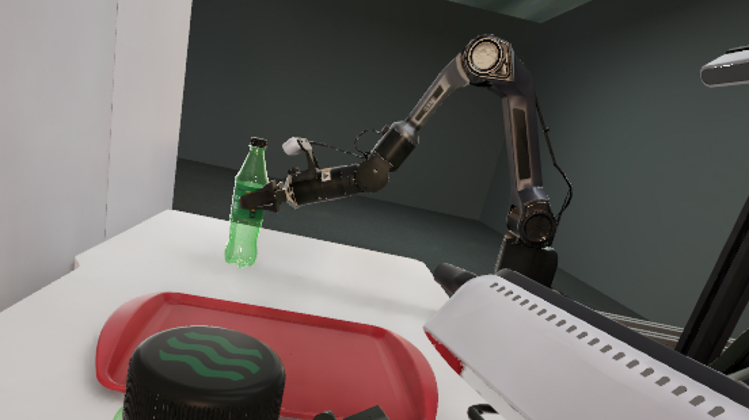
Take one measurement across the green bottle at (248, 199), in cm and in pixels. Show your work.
Real size ≈ 22.2 cm
Endpoints: (238, 267), (257, 147)
Size in pixels = √((257 - 238)² + (267 - 147)²) = 121 px
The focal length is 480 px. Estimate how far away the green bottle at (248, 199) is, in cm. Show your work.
Distance from the camera = focal length · real size / size in pixels = 480 · 22.2 / 121 = 88.1 cm
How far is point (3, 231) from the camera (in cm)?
59.5
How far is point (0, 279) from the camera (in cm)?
60.8
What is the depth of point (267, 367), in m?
0.088
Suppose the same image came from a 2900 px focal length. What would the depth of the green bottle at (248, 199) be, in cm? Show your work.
Distance from the camera = focal length · real size / size in pixels = 2900 · 22.2 / 121 = 532.1 cm
